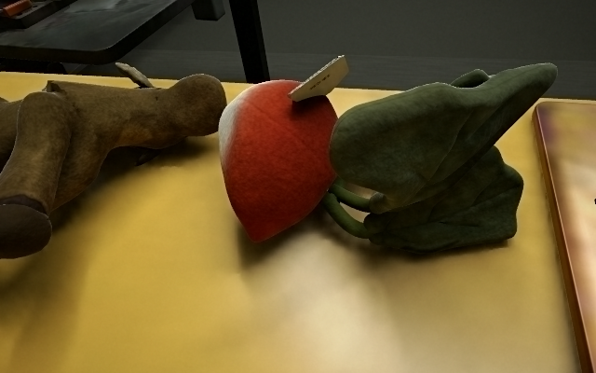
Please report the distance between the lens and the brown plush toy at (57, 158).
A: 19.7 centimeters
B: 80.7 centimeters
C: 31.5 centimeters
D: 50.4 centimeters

A

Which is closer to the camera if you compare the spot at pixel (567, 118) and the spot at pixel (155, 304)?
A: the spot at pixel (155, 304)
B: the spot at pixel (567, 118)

A

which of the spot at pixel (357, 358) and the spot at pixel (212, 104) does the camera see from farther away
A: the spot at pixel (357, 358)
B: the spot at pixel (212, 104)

B

